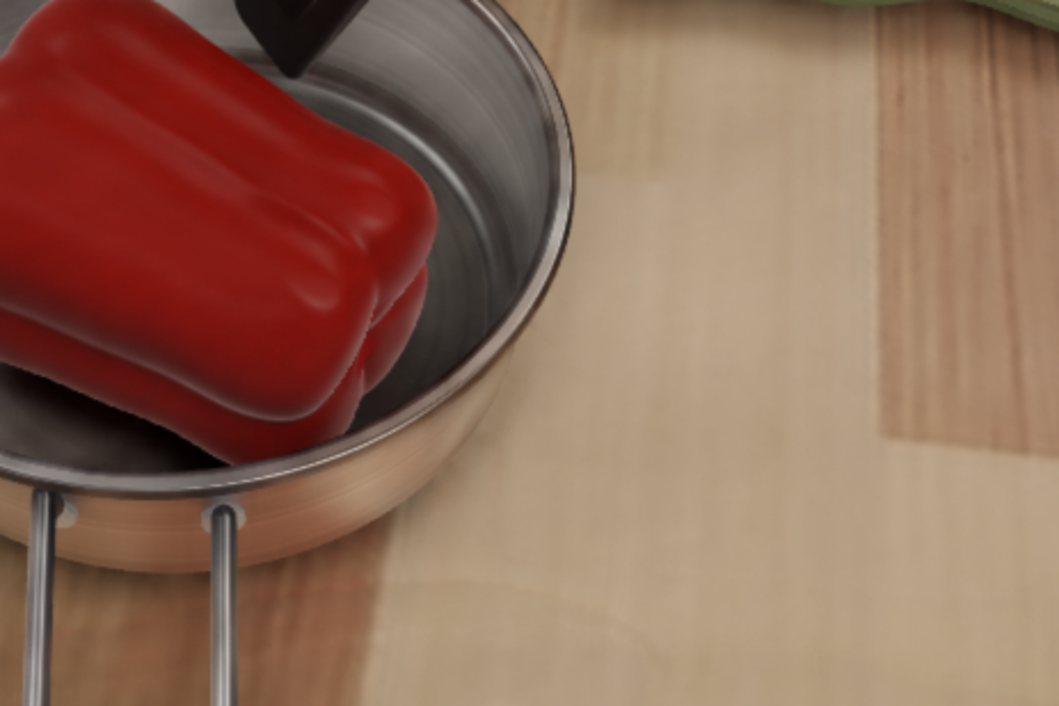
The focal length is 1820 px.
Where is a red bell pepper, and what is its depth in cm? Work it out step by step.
Pixel: (218, 231)
Opposite edges: (50, 378), (249, 68)
Size in pixels = √((249 - 50)² + (378 - 68)²) = 368 px
Physical size ≈ 4.4 cm
Depth = focal length × physical size / size in pixels = 1820 × 4.4 / 368 = 21.8 cm
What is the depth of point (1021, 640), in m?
0.215
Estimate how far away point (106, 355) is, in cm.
21.4
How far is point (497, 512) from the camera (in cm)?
22.7
